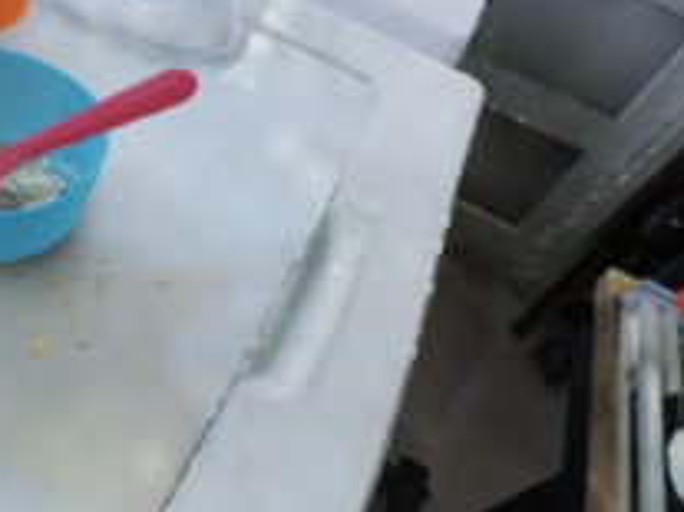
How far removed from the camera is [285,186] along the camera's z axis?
0.38 meters

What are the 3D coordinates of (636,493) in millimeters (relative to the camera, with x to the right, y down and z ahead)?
(262, 226, 566)

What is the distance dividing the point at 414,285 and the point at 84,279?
20.2 cm

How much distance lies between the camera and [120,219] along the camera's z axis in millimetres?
302

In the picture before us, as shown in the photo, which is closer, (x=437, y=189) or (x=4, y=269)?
(x=4, y=269)

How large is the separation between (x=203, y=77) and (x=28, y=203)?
190mm

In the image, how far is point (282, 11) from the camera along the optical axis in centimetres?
54.7

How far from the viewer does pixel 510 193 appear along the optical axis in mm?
1761

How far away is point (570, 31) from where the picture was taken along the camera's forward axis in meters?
1.49

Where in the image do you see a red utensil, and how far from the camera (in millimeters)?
(130,104), 272 millimeters

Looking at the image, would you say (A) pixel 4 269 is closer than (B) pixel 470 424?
Yes

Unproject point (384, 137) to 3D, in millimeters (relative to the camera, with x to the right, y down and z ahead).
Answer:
(25, -88, 471)

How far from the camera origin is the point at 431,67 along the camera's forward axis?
57.5cm

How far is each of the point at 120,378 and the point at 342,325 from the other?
5.16 inches

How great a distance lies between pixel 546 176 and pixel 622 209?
0.20 metres

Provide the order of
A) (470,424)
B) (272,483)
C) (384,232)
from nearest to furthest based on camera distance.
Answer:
(272,483) → (384,232) → (470,424)

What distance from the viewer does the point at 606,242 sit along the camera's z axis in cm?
158.7

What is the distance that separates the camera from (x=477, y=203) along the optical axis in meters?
1.81
